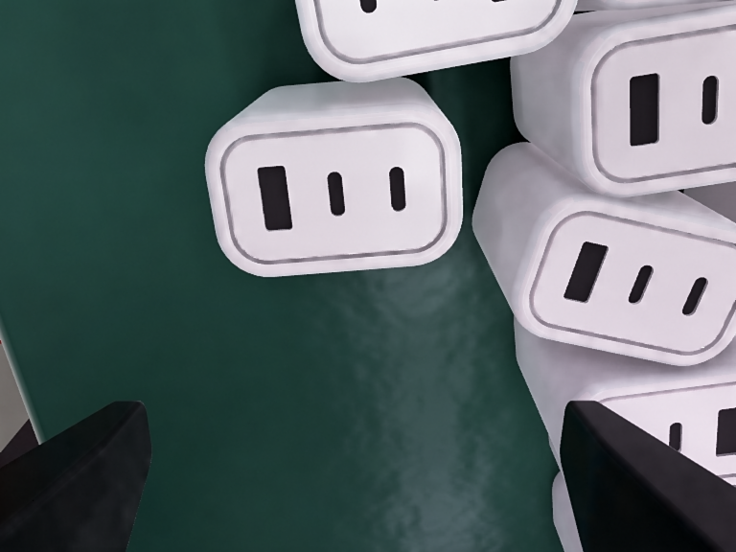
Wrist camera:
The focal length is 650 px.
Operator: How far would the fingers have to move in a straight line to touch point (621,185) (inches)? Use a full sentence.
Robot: Measured from the fingertips, point (621,185) is 2.4 in away.
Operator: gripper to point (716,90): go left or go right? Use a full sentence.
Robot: Horizontally, point (716,90) is offset from the gripper to the right.
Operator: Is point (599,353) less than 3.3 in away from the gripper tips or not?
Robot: Yes
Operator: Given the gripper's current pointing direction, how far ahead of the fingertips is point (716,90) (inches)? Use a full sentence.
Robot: In the pointing direction, the distance still to close between the jaws and point (716,90) is 1.2 in.
